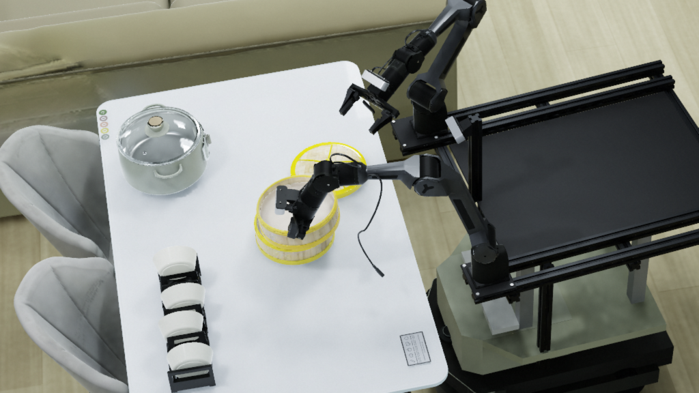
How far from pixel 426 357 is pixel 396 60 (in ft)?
2.733

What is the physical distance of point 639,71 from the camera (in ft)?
15.495

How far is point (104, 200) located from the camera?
4.733m

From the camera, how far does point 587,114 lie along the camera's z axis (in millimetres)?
4644

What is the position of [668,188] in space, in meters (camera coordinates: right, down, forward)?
(0.879, -0.022, 4.418)

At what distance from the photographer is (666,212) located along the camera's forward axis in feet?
14.290

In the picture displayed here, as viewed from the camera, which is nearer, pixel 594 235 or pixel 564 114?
pixel 594 235

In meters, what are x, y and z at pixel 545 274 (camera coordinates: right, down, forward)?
(0.514, 0.205, 4.201)

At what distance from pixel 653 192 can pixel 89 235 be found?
1.607 m

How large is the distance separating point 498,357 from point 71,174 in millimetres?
1343

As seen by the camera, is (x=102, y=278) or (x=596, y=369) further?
(x=596, y=369)

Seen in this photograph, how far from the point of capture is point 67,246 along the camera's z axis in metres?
4.329

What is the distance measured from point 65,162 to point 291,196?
0.895 meters

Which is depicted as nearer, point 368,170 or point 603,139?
point 368,170

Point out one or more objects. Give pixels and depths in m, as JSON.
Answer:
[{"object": "cookware", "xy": [177, 137], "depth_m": 4.395}, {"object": "black bowl rack", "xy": [185, 384], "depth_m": 3.961}, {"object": "bamboo steamer basket", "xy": [275, 235], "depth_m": 4.131}, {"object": "electric cooking pot", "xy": [143, 175], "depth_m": 4.385}, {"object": "white bowl", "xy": [185, 299], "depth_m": 4.048}]

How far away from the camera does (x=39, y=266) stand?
161.96 inches

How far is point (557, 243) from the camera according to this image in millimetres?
4301

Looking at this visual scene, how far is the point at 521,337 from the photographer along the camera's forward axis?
15.047ft
